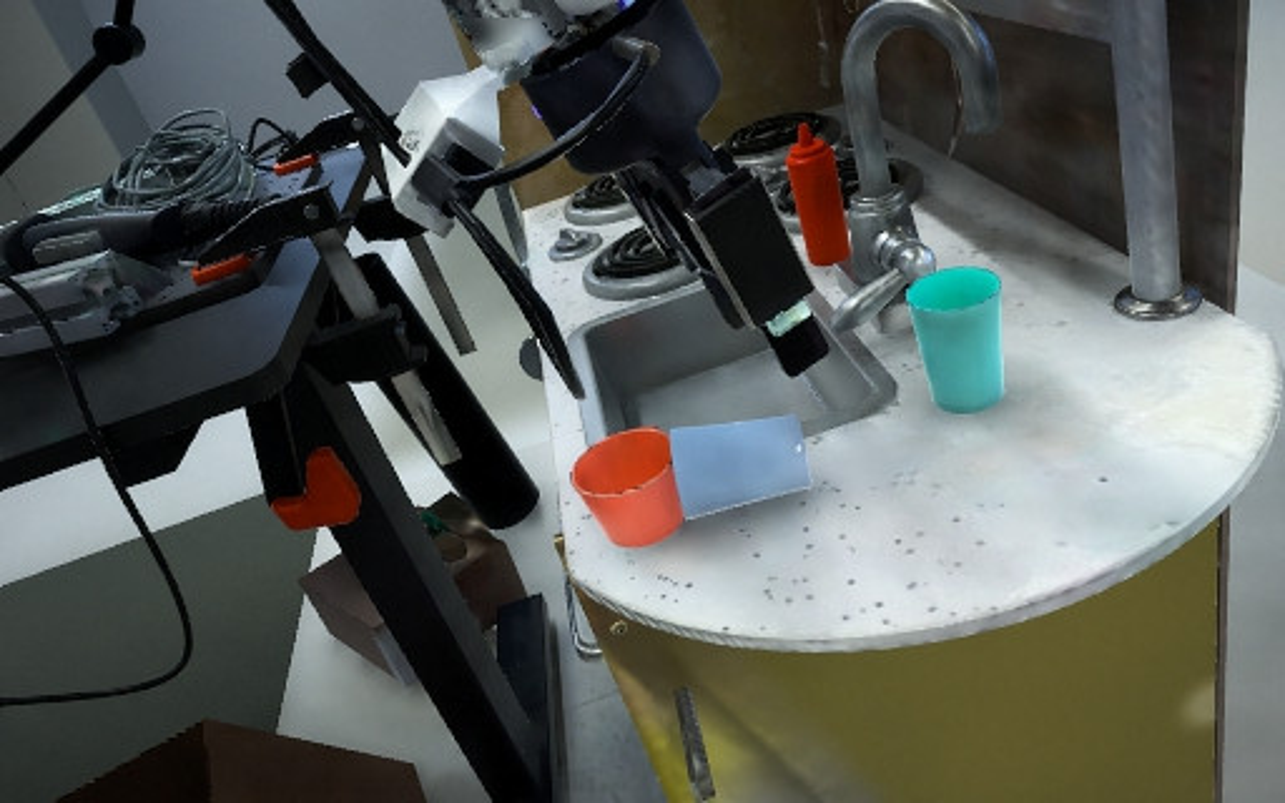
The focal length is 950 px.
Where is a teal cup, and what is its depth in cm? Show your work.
Position in the image: (949, 337)
Opposite edges: (953, 268), (957, 414)
Size in the image = sqrt((957 - 953)**2 + (414 - 268)**2) = 146 px
Real size ~ 7.8 cm
Distance from the camera = focal length * real size / size in the image = 950 * 7.8 / 146 = 50.8 cm
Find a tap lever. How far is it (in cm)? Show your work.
Position in the image: (912, 257)
Opposite edges: (833, 315), (923, 246)
Size in the image = sqrt((923 - 833)**2 + (315 - 246)**2) = 113 px
Real size ~ 6.7 cm
Distance from the camera = focal length * real size / size in the image = 950 * 6.7 / 113 = 56.3 cm
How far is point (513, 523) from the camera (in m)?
1.54
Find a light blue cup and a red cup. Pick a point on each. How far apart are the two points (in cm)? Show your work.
Light blue cup: pixel (739, 447), depth ~ 47.4 cm
Red cup: pixel (626, 500), depth ~ 47.0 cm
Difference in the image plane ~ 6.2 cm
Depth difference = 47.4 - 47.0 = 0.4 cm
Distance = sqrt(difference in the image plane**2 + depth difference**2) = sqrt(6.2**2 + 0.4**2) = 6.2 cm
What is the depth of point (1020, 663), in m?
0.63
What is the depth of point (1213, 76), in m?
0.47
